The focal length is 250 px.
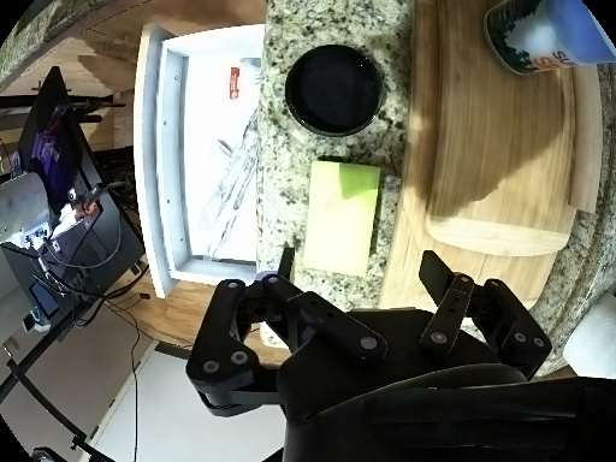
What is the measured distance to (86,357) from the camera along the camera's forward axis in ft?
3.435

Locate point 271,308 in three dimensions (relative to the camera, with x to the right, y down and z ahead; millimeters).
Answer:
(-17, 37, 112)

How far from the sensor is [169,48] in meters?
0.265

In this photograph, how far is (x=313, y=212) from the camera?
250 mm

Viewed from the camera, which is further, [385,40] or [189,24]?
[189,24]

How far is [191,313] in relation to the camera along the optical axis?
1.426 metres

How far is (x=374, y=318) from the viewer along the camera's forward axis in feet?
0.300

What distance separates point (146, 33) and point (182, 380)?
1781mm

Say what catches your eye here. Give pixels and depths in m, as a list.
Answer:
- plastic wrapped utensils (235, 187): 0.374 m
- yellow sponge (330, 238): 0.252 m
- open drawer (175, 135): 0.351 m

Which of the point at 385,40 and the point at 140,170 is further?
the point at 140,170

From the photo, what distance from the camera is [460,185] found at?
0.219 metres

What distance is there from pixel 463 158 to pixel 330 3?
0.722 ft

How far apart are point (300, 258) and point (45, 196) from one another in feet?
1.904

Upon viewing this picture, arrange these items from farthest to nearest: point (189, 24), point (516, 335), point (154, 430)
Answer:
1. point (154, 430)
2. point (189, 24)
3. point (516, 335)

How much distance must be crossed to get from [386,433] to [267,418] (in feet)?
5.132

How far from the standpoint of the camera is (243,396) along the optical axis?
0.216 feet

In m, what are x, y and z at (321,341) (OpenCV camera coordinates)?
(0.005, 0.038, 0.080)

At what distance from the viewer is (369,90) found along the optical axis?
0.219 m
